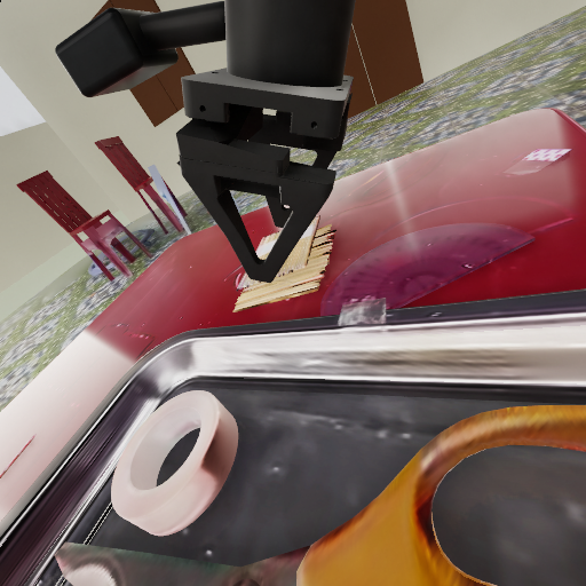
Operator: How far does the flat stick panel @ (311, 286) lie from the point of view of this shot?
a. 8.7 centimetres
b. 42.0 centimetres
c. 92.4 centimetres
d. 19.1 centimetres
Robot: d
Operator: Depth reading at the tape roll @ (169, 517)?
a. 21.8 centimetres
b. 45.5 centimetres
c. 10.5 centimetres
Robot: c
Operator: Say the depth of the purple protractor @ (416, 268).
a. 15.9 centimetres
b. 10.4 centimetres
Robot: a
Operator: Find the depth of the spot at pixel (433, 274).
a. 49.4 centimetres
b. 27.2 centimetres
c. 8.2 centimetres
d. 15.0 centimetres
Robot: d
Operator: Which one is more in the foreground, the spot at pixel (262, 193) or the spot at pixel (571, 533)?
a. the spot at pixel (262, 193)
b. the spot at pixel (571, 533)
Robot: b
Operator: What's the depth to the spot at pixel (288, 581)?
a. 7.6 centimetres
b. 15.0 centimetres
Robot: a
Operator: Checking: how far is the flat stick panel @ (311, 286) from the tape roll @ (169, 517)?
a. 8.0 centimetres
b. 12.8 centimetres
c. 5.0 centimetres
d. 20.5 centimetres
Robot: b
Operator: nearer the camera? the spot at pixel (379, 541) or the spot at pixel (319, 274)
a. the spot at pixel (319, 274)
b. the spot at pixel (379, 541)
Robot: b
